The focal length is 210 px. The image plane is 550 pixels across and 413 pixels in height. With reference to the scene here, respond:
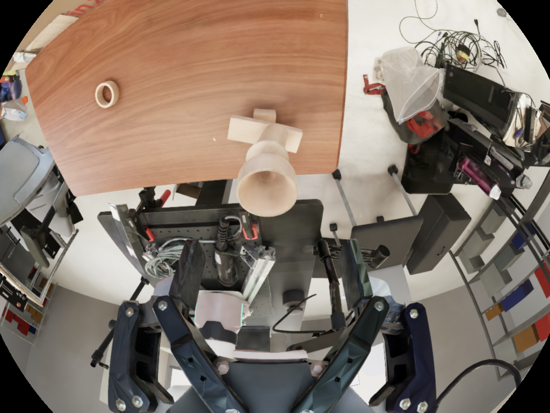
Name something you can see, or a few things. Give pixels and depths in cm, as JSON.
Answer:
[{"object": "black computer", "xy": [492, 115], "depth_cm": 50.6}, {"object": "wooden cup", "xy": [269, 167], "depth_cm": 14.2}, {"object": "corded black cylinder", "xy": [228, 277], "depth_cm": 51.4}]

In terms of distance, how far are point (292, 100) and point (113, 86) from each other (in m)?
0.266

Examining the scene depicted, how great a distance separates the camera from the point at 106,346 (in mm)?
328

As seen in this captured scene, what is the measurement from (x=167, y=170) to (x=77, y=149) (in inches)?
8.58

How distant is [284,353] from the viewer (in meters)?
0.070

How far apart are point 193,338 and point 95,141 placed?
1.277 ft

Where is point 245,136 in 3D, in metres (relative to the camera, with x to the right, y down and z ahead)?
(-0.036, -0.085, 0.244)

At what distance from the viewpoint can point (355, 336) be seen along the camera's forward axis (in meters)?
0.069

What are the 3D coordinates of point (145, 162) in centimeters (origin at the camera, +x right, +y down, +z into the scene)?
(-22.2, -7.5, 30.5)

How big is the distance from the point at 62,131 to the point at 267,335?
112.0cm

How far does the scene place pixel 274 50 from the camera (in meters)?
0.209

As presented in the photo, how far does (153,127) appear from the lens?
26.7 cm

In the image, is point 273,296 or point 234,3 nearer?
point 234,3

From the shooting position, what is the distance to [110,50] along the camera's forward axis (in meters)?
0.173

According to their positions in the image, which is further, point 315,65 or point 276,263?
point 276,263

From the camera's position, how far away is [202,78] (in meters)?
0.227

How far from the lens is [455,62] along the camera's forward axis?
669mm

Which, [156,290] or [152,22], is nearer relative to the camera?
[156,290]
